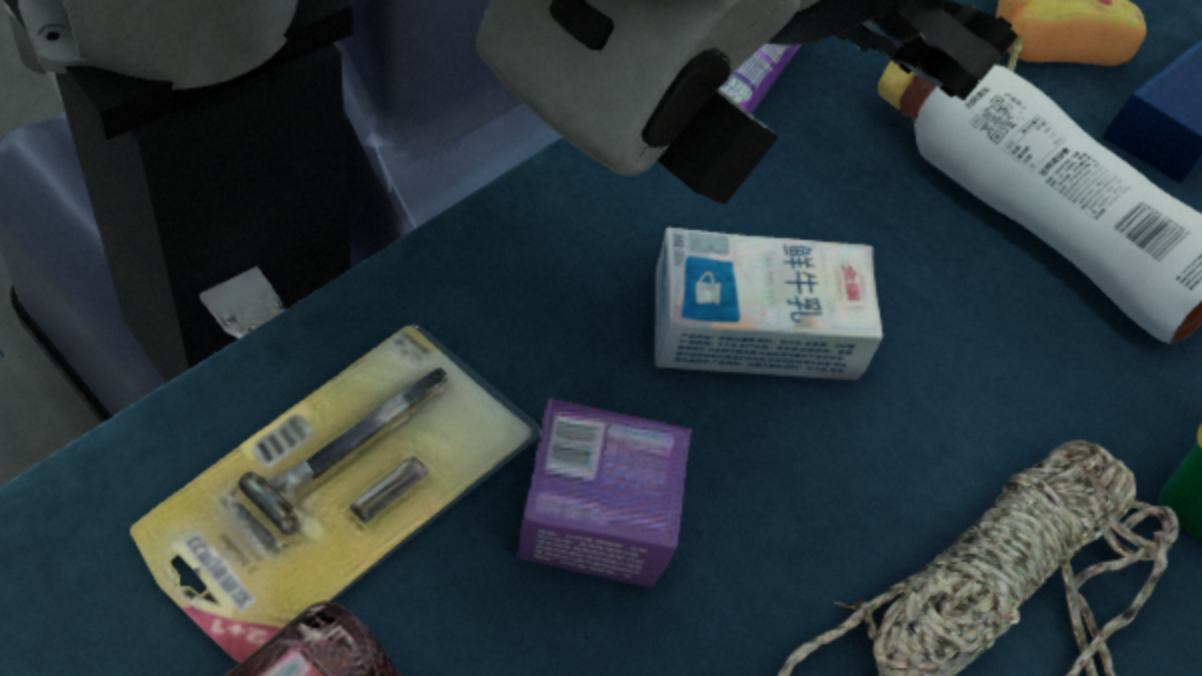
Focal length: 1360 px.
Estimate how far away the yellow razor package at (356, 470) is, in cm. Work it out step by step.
Physical span ≈ 19.5 cm
Endpoints: (176, 603), (483, 378)
Span in the image = √((483 - 176)² + (603 - 378)²) = 381 px
Distance = focal length × physical span / span in the image = 1360 × 19.5 / 381 = 69.6 cm
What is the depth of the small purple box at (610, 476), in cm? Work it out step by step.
Physical span ≈ 7.7 cm
Endpoints: (590, 573), (624, 414)
Span in the image = √((624 - 590)² + (573 - 414)²) = 163 px
Distance = focal length × physical span / span in the image = 1360 × 7.7 / 163 = 64.2 cm
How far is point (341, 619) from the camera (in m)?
0.58
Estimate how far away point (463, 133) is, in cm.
101.9
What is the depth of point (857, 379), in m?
0.71
